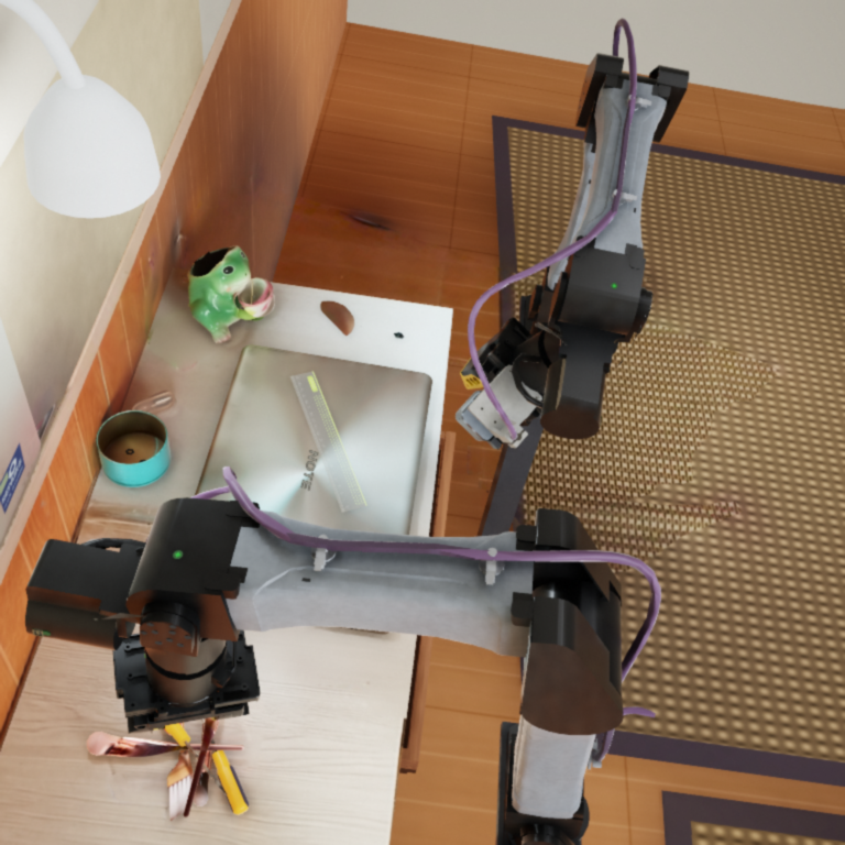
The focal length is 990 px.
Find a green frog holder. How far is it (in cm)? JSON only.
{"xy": [222, 270], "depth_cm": 124.0}
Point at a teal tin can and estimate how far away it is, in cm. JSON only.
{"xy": [125, 437], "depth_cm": 117.0}
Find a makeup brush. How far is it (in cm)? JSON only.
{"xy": [210, 732], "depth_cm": 94.0}
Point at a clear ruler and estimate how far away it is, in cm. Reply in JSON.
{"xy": [354, 498], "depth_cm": 112.6}
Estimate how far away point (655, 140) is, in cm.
103.8
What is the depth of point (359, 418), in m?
1.201
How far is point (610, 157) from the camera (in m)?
0.930
